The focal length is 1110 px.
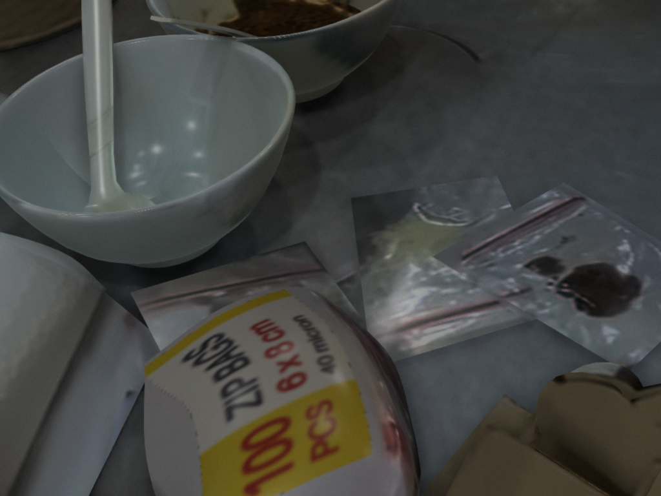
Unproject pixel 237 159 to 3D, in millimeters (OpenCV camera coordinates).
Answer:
(-32, -31, 384)

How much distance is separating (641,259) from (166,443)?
0.154 metres

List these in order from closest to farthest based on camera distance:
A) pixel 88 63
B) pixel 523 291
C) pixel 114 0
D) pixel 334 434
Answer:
pixel 334 434 < pixel 523 291 < pixel 88 63 < pixel 114 0

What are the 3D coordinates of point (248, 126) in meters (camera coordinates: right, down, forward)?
(-0.028, -0.042, 0.382)

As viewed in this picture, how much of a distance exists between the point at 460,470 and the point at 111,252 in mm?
128

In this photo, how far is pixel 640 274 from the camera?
332mm

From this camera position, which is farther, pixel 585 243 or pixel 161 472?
pixel 585 243

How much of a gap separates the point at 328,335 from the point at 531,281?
7.4 cm

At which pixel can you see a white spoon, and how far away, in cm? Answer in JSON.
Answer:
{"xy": [93, 53], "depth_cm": 38.5}

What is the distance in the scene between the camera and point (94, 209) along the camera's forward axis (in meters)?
0.378

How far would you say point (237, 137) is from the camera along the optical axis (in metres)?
0.386

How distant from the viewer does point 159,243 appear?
32.9 centimetres

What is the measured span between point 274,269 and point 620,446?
0.400 ft

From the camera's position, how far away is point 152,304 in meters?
0.335

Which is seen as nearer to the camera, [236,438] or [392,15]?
[236,438]

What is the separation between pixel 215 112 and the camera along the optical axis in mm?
391

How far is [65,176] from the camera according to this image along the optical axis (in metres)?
0.381

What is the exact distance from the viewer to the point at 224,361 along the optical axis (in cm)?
29.1
